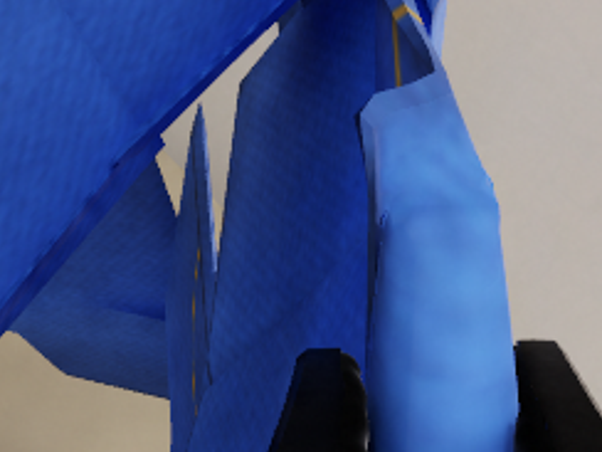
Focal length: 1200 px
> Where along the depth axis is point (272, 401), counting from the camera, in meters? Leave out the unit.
0.21
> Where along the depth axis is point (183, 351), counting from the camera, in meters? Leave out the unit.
0.31
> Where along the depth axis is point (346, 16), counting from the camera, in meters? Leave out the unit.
0.25
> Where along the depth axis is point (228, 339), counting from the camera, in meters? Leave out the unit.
0.25
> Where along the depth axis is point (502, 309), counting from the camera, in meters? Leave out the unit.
0.10
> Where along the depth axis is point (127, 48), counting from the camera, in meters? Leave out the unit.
0.19
